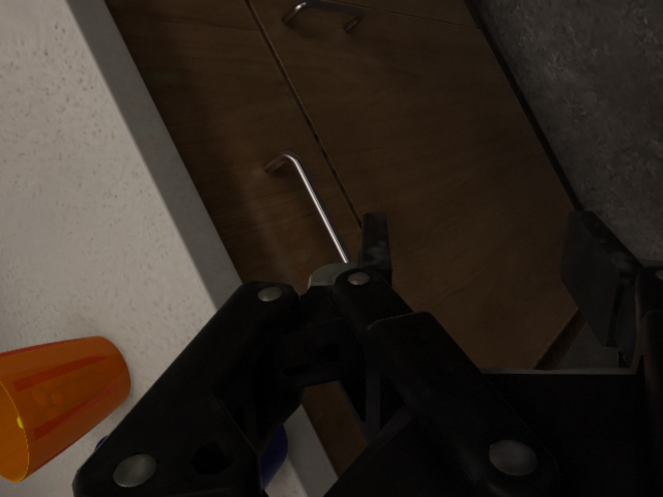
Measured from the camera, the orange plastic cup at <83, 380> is 14.7 inches away.
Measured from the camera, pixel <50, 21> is 14.4 inches away.
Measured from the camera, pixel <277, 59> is 20.4 inches away.
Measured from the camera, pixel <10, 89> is 16.2 inches away.
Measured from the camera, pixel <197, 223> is 14.1 inches away.
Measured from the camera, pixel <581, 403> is 3.6 inches away.
